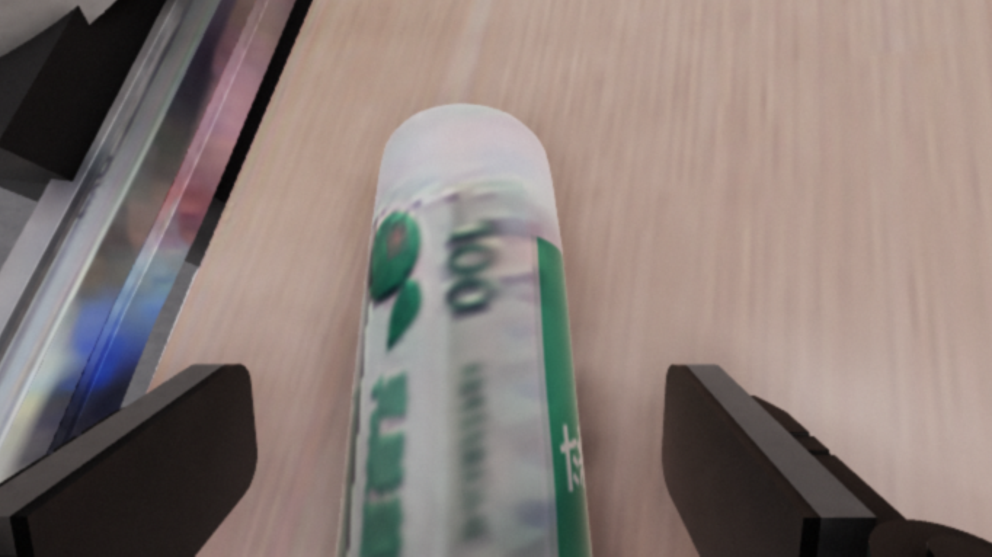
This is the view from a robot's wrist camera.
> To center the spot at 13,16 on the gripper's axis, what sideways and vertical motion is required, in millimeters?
Go 131 mm left and 82 mm up.
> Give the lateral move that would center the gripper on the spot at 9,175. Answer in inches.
About 5.9 in left.
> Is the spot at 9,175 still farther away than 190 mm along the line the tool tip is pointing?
no
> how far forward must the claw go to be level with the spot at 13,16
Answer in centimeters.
7.0 cm along the approach axis.
